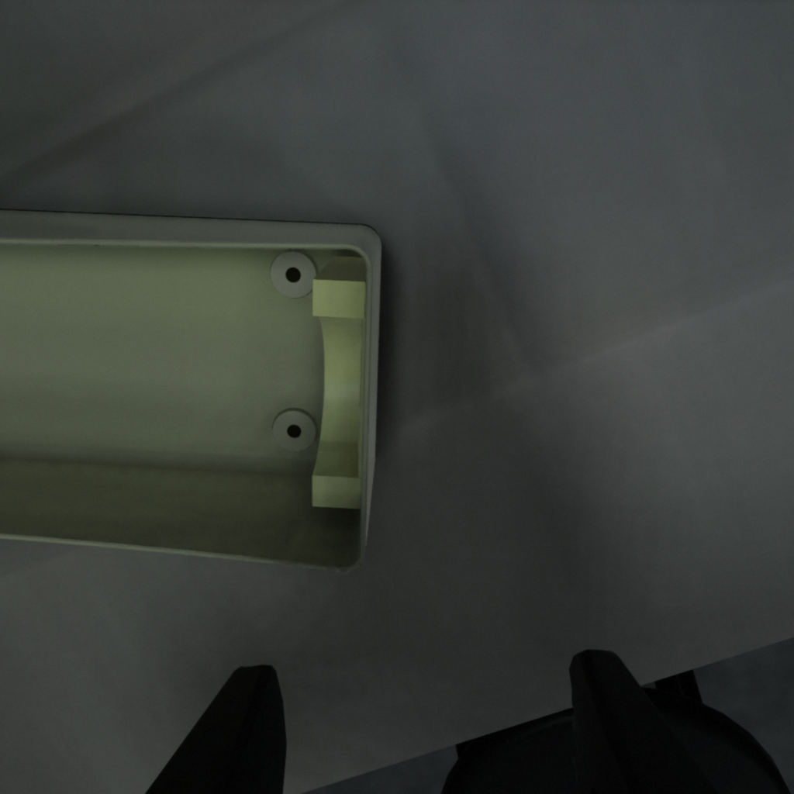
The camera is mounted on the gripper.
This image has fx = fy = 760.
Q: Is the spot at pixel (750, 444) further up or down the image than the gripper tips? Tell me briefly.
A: In the image, the spot at pixel (750, 444) appears further up.
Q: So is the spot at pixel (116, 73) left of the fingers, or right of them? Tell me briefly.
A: Confirmed: left.
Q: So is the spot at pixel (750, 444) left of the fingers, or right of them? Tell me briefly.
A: Confirmed: right.
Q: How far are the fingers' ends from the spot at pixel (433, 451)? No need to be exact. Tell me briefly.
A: 0.16m.
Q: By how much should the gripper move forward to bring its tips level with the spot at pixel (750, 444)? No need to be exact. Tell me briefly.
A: Estimated 0.14m.
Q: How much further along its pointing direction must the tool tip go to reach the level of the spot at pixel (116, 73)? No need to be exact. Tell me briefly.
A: 0.18m ahead.
